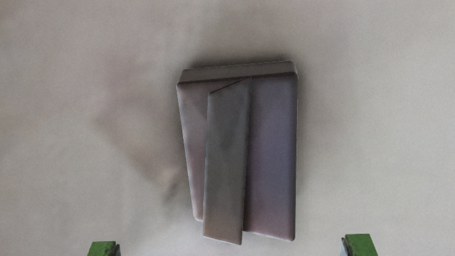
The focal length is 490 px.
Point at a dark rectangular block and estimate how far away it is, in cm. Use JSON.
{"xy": [241, 151], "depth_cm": 19.8}
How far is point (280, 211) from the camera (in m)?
0.209
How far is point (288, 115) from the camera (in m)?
0.195
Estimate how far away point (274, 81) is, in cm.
19.1
